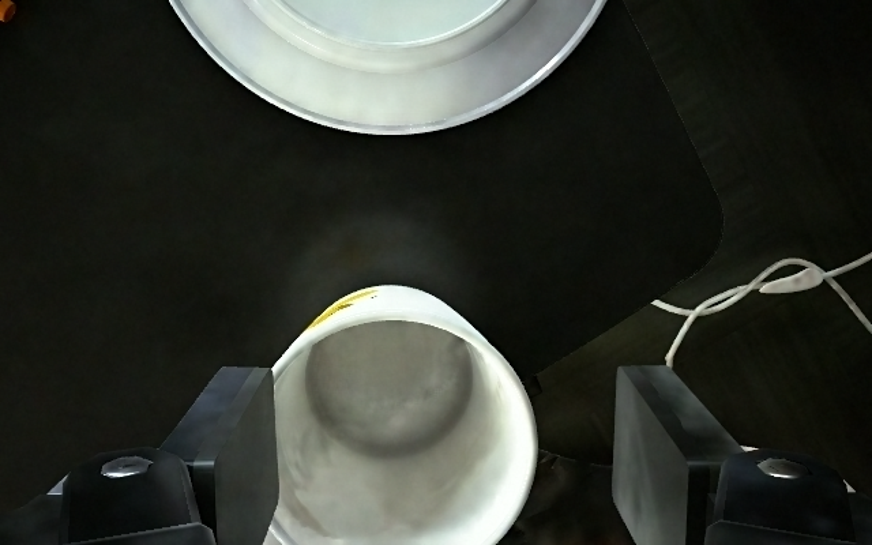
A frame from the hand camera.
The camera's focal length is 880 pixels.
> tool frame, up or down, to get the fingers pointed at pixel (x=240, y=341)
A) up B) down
B
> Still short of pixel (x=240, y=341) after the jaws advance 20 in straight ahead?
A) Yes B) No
B
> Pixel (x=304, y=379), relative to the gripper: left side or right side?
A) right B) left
B
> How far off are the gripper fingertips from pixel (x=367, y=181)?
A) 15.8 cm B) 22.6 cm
B
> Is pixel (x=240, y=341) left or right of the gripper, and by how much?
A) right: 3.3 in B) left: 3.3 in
B
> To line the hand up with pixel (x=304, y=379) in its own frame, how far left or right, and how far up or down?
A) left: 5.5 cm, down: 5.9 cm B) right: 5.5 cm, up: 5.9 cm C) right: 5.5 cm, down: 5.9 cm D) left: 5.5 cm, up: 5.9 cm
A
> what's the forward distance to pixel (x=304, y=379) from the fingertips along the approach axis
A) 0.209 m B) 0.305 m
A
